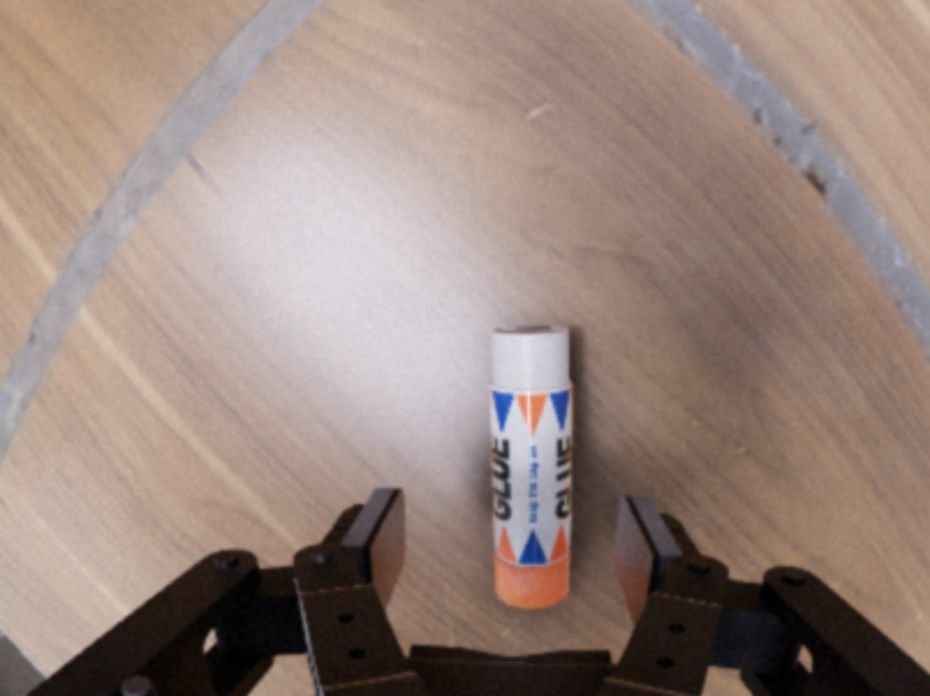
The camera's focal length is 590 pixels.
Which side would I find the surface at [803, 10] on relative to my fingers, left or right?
Right.
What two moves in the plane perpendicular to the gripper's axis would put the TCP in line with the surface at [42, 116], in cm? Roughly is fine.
21 centimetres to the left / 15 centimetres up.
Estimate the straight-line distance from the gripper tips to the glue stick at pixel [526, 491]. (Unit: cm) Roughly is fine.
4 centimetres.
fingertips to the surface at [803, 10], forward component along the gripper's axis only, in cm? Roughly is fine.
6 centimetres.
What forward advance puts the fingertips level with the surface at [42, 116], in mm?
64 millimetres.
